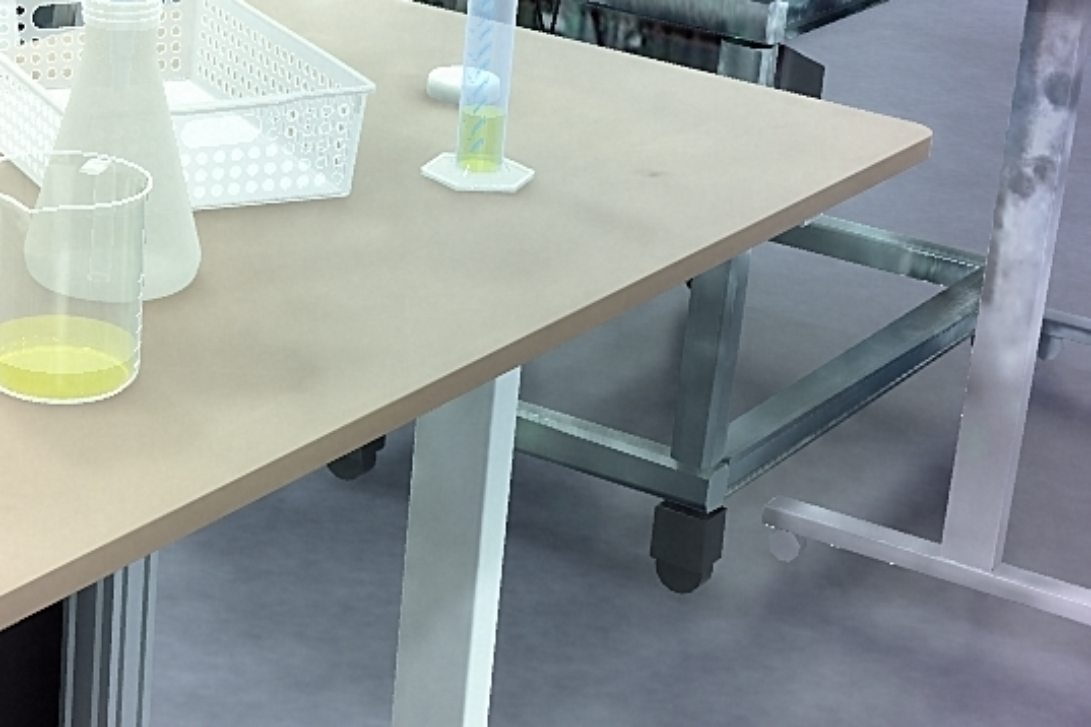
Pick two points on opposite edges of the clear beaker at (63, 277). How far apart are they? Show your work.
Real size ≈ 14.1 cm
Endpoints: (63, 150), (63, 404)
Size in pixels = 404 − 150 = 254 px
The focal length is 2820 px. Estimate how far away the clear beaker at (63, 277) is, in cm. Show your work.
Distance from the camera = focal length × real size ÷ size in pixels = 2820 × 14.1 ÷ 254 = 156.5 cm
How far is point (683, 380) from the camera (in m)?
3.246
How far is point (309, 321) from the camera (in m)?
1.613
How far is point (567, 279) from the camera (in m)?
1.709
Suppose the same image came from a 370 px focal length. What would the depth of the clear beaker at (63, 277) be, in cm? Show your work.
Distance from the camera = focal length × real size ÷ size in pixels = 370 × 14.1 ÷ 254 = 20.5 cm
